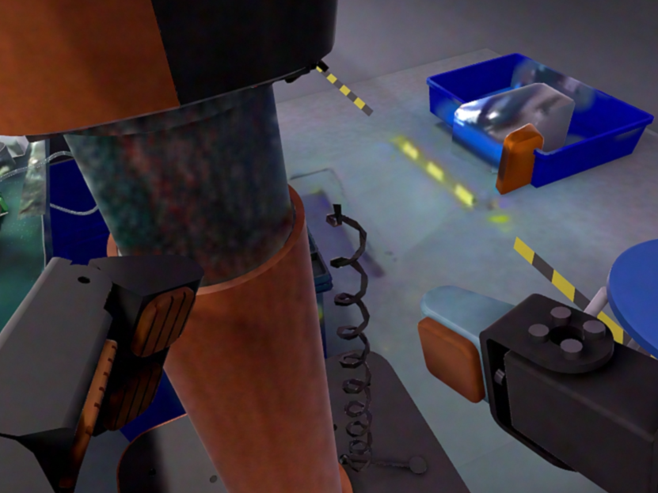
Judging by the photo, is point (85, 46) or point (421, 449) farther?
point (421, 449)

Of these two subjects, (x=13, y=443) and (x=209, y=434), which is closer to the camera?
(x=13, y=443)

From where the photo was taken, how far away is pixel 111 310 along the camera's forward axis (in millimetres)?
107

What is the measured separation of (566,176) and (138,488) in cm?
169.8

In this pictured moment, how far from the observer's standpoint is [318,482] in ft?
1.950

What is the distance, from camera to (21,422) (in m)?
0.069

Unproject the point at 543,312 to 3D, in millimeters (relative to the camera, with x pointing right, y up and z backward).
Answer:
(46, -14, -107)

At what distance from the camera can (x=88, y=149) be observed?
27.5cm

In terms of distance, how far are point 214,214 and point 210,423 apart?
0.244 meters

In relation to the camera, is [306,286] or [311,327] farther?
[311,327]

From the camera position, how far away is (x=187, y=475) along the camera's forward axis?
2.702 ft

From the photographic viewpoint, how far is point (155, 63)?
0.661 ft

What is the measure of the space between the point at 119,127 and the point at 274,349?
0.220m

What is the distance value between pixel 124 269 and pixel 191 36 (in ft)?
0.414

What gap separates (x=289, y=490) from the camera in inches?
22.02

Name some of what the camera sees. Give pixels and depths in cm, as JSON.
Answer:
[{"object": "orange block", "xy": [511, 153], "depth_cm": 166.5}]

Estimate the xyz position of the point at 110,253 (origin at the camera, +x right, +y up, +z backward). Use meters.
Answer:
(-0.167, -0.006, -0.371)

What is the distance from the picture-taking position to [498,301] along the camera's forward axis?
121 mm
